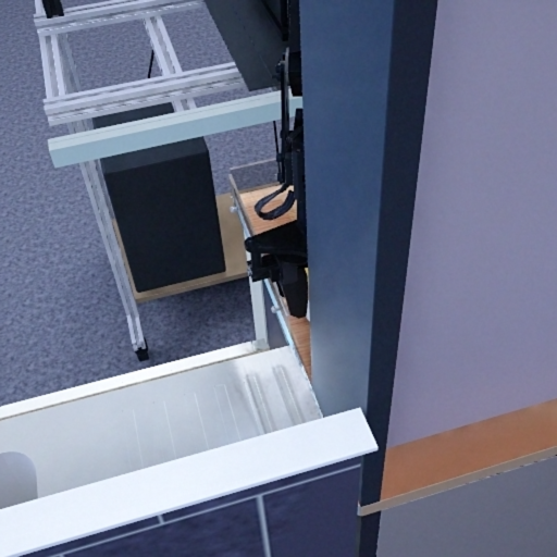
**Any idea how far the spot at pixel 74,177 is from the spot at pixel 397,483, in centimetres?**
136 cm

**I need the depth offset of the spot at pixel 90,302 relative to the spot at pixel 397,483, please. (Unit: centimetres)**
93 cm

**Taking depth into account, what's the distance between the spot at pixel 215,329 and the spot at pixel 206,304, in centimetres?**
6 cm

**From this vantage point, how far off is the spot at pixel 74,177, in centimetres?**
161 cm

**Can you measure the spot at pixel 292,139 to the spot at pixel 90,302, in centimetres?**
104 cm

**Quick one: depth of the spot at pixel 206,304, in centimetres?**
132 cm

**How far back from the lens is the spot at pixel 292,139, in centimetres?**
37 cm

